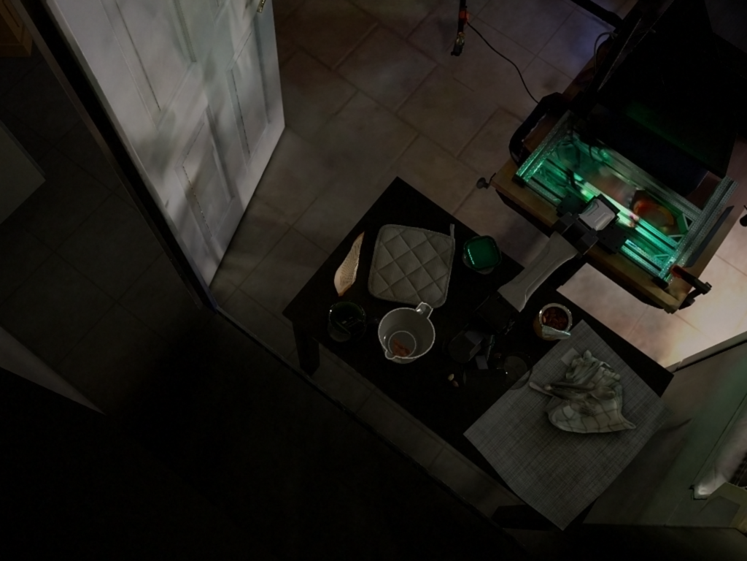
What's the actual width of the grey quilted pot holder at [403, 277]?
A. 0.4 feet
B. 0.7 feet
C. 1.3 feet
B. 0.7 feet
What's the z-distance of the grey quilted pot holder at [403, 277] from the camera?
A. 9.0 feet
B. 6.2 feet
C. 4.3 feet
B. 6.2 feet
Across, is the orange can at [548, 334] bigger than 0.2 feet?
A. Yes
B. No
A. Yes
